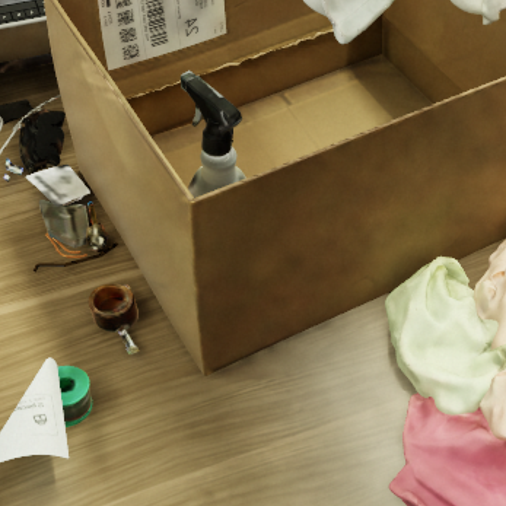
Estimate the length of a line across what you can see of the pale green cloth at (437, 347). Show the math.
True span ≈ 9.6 cm
Edges: (404, 372), (478, 317)
Span in the image = √((478 - 404)² + (372 - 317)²) = 92 px
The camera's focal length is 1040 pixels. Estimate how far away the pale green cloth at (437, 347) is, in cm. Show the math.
Distance = focal length · true span / span in the image = 1040 · 9.6 / 92 = 108.5 cm
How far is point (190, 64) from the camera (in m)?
1.25
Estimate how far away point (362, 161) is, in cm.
97.8
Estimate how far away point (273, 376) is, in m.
1.08
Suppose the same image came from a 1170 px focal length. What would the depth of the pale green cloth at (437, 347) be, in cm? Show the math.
Distance = focal length · true span / span in the image = 1170 · 9.6 / 92 = 122.1 cm
